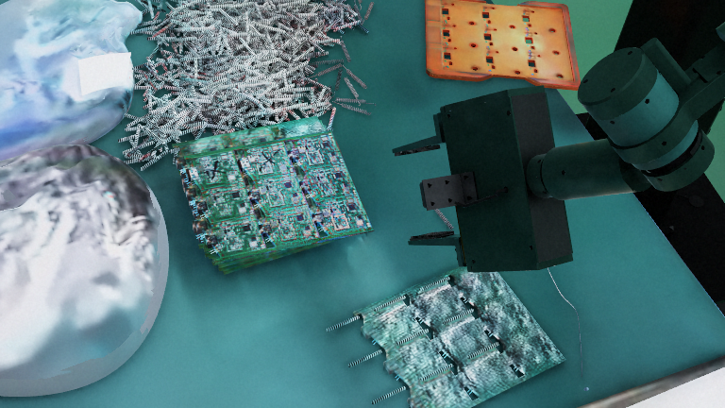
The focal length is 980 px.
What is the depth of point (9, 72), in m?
1.255
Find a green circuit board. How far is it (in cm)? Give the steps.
Pixel: (229, 217)
Opposite edges: (197, 210), (351, 178)
Apparent size = √((351 - 197)² + (210 - 178)²) = 157 px
Actual size ≈ 18.2 cm
Depth = focal length × actual size / apparent size = 980 × 18.2 / 157 = 113.6 cm
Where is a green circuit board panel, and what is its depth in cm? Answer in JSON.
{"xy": [284, 127], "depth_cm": 118.9}
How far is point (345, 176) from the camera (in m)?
1.141
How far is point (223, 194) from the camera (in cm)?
110.7
